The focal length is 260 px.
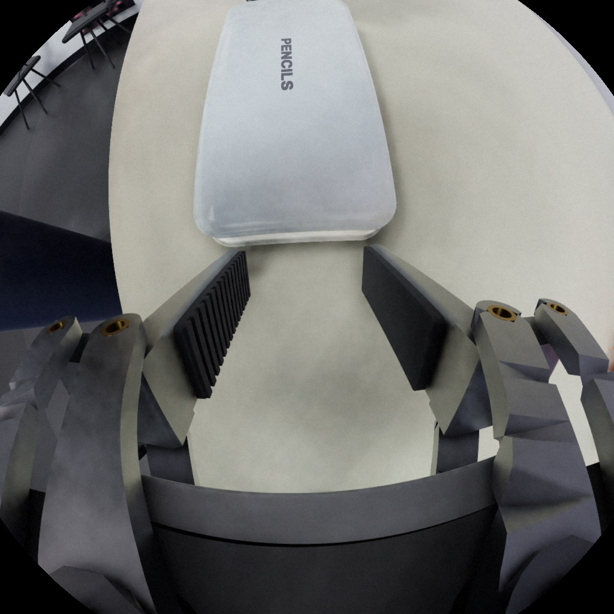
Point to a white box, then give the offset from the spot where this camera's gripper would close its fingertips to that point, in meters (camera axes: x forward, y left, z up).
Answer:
(255, 184), offset (-0.015, 0.020, 0.033)

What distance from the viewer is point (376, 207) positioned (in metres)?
0.096

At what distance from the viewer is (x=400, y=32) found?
0.389 ft

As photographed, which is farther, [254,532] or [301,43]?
[301,43]

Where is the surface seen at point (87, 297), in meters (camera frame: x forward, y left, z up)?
(0.333, 0.382, 0.016)

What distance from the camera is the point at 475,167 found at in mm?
123

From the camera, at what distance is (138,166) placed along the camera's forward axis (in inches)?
4.73

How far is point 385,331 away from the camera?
0.079m

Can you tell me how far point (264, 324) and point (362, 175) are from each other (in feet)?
0.269

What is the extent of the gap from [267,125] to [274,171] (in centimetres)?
2.5

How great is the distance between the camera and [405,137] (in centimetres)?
12.2

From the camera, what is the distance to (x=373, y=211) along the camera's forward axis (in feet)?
0.315

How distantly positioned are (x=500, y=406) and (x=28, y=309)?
45.2cm

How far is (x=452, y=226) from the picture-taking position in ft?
0.405

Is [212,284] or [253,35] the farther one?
[253,35]

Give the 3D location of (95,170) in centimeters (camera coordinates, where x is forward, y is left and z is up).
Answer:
(86.3, 108.1, 69.8)

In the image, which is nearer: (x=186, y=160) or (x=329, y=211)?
(x=329, y=211)

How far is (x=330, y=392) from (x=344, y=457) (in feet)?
0.139
